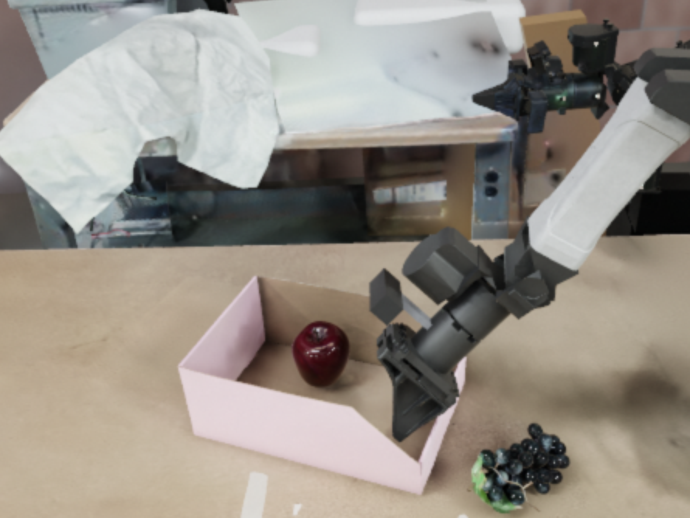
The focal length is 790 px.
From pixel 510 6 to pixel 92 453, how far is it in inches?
65.66

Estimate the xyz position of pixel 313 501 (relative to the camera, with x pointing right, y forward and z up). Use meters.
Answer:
(-0.036, 0.912, -0.283)

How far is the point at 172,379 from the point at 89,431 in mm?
137

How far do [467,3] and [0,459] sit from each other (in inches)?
67.21

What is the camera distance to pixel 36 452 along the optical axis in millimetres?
1000

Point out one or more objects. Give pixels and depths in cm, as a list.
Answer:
- dark red apple (313, 348): 102.9 cm
- dark grapes (535, 452): 88.8 cm

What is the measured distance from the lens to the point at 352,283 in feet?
4.241

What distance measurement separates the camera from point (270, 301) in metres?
1.124

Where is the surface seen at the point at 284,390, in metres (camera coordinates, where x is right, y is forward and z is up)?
(-0.083, 1.074, -0.180)

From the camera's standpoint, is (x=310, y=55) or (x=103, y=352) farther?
(x=310, y=55)

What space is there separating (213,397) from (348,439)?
0.176 meters

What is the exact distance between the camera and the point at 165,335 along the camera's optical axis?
119.6 cm

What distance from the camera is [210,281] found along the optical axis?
4.323ft

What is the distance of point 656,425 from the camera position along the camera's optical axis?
38.98 inches

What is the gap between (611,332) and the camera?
1.151 meters

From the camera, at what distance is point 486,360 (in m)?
1.111

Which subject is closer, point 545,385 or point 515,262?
point 515,262
